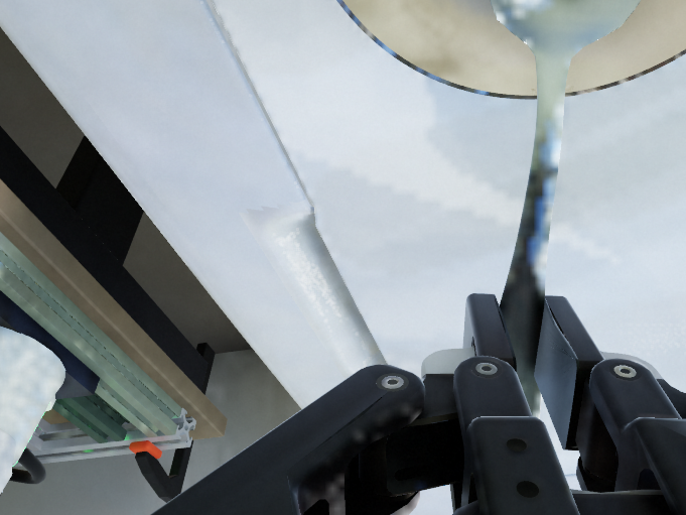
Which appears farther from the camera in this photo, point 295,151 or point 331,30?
point 295,151

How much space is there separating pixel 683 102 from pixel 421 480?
0.203m

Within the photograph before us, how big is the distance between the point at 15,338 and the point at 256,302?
38.4 cm

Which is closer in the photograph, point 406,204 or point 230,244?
point 406,204

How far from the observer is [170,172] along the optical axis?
0.979 feet

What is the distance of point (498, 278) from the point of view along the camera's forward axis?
0.336m

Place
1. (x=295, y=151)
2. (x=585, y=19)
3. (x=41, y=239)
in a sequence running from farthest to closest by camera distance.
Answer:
(x=41, y=239) → (x=295, y=151) → (x=585, y=19)

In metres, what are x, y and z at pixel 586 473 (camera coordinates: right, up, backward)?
(0.049, -0.044, -0.127)

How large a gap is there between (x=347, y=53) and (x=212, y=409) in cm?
72.7

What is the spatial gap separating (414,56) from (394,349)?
241mm

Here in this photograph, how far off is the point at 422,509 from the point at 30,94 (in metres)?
1.232

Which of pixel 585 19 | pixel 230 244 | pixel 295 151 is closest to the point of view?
pixel 585 19

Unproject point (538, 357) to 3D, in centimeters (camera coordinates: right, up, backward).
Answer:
(5.0, -2.5, -16.1)

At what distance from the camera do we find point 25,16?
0.247m

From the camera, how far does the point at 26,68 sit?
1.366m

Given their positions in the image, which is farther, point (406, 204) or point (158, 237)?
point (158, 237)

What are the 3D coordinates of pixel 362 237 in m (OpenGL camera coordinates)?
(0.010, 0.010, -0.319)

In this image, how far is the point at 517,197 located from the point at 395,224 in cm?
5.9

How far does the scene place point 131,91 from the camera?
0.876 ft

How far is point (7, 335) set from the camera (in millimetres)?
641

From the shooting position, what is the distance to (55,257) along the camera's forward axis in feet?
2.161

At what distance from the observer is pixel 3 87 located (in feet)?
4.618

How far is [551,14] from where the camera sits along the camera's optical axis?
139 millimetres
